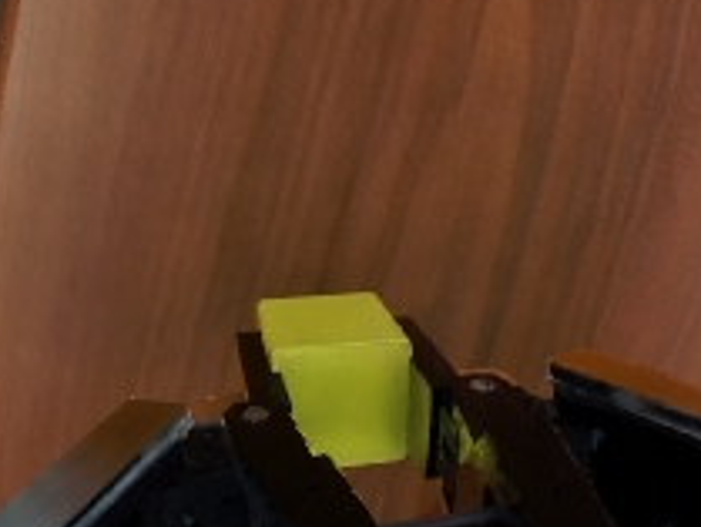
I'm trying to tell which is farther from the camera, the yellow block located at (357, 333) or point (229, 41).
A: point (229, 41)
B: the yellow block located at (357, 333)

A

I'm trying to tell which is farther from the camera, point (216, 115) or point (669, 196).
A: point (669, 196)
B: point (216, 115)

A

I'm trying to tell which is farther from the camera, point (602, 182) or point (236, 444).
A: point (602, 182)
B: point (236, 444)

A

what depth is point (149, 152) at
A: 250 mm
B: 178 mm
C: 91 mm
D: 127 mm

B

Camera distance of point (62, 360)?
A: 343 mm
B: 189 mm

B

